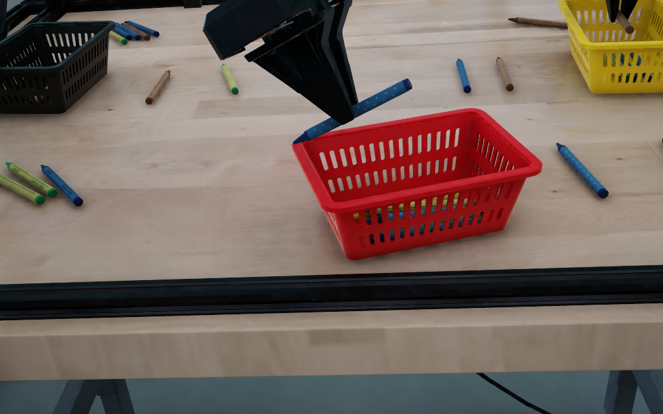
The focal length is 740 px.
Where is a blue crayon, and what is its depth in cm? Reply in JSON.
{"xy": [384, 94], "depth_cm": 47.8}
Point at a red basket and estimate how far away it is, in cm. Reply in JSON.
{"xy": [355, 246], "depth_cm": 51.6}
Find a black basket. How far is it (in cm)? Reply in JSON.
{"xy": [86, 68], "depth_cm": 82.8}
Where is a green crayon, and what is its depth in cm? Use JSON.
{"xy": [37, 196], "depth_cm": 62.1}
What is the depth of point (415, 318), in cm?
46.9
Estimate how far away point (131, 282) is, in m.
0.494
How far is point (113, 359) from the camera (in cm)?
48.8
